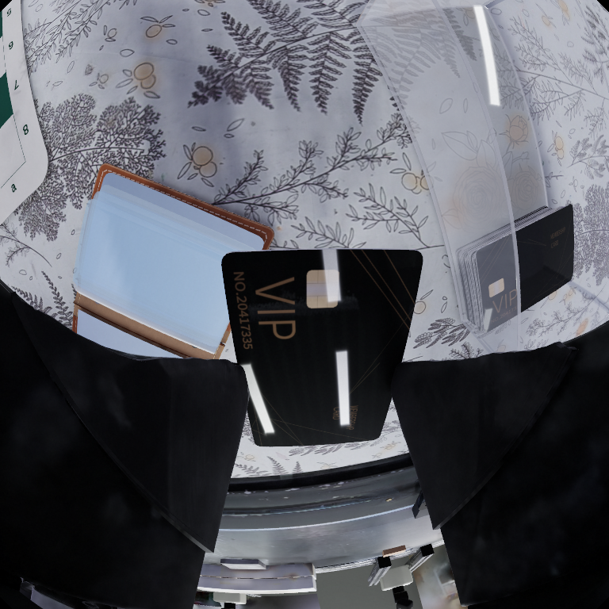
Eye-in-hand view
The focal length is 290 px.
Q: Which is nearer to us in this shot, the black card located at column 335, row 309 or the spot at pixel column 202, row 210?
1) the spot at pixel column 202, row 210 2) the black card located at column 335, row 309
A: 2) the black card located at column 335, row 309
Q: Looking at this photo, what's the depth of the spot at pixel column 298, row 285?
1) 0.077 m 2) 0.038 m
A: 1) 0.077 m
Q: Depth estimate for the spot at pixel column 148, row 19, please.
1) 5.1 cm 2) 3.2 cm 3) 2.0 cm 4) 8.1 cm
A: 4) 8.1 cm
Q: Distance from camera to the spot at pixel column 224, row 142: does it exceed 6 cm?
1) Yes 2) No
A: 1) Yes
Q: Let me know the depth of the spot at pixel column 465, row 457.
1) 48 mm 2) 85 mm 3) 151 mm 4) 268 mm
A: 1) 48 mm
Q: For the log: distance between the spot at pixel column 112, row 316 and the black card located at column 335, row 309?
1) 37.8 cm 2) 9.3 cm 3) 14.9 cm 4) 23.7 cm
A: 3) 14.9 cm
